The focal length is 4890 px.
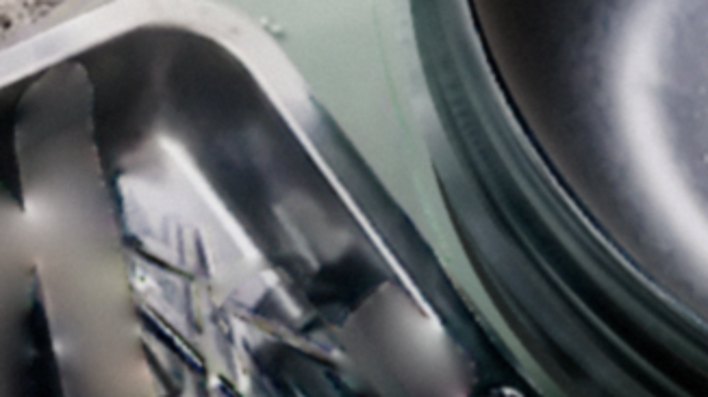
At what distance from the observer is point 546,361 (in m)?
1.40

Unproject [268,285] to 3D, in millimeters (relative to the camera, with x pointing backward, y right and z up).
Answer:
(-1415, -25, -25)

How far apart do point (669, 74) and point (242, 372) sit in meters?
0.16

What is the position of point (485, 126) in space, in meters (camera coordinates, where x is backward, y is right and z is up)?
(-1.346, 0.036, 0.020)

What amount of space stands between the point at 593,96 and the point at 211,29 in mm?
115

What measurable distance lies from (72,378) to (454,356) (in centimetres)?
11.1

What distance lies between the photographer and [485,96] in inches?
53.13

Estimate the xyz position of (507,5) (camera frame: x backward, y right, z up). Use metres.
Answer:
(-1.400, 0.044, 0.055)

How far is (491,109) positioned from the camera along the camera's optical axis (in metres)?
1.35

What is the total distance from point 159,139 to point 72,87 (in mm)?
39

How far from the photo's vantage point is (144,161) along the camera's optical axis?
1.46 m

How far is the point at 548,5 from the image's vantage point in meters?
1.43

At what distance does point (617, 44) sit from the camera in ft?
4.76

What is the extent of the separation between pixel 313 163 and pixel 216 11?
56 millimetres

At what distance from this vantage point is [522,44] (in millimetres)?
1401

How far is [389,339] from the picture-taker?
143.2 centimetres

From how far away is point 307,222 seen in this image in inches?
56.83

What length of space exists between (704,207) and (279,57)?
133mm
